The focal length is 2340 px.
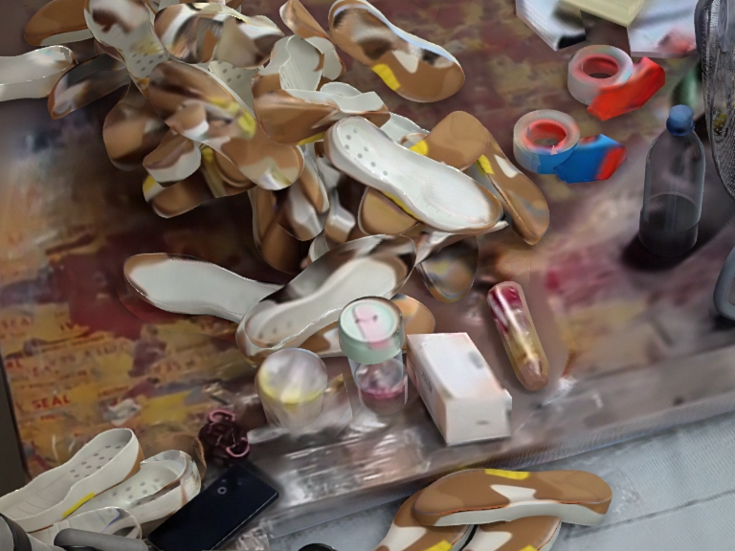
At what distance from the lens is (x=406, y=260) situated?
3.261m

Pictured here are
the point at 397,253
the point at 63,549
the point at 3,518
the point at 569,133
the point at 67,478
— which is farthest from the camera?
the point at 569,133

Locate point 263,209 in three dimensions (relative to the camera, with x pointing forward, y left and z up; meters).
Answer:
(3.412, 0.151, 0.096)

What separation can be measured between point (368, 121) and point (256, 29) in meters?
0.238

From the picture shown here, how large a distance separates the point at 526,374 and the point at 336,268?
0.304 m

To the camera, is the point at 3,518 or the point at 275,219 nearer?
the point at 3,518

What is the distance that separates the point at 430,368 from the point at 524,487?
0.666ft

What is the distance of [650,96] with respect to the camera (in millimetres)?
3623

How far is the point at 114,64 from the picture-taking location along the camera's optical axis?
11.657ft

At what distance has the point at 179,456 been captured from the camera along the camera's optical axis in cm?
310.1

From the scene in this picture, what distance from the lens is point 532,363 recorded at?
319.6 cm

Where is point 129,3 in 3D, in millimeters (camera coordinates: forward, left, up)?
(3574, 363, 416)

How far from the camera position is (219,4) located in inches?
130.33

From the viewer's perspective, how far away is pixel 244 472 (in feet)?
10.208

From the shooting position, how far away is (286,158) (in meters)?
3.296

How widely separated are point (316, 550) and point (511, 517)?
1.585 feet

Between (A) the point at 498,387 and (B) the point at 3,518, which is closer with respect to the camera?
(B) the point at 3,518
